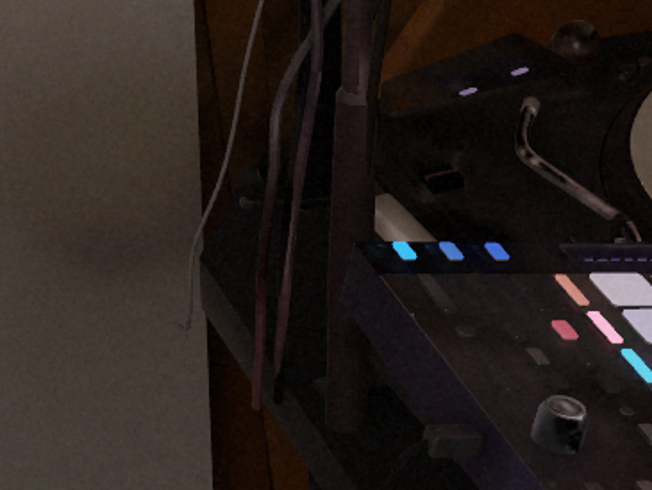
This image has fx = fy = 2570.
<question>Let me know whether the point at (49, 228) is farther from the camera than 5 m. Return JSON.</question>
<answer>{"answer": false}</answer>
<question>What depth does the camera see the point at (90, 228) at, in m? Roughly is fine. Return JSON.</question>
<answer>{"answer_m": 2.1}</answer>
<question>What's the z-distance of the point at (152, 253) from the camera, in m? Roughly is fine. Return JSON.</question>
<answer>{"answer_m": 2.1}</answer>
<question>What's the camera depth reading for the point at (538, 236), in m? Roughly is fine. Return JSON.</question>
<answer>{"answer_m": 1.4}</answer>
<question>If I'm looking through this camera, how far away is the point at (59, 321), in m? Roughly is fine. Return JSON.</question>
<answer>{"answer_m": 2.1}</answer>
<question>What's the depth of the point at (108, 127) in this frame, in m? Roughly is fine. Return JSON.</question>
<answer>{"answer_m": 2.0}</answer>
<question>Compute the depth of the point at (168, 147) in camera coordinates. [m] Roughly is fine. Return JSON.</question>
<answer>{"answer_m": 2.0}</answer>
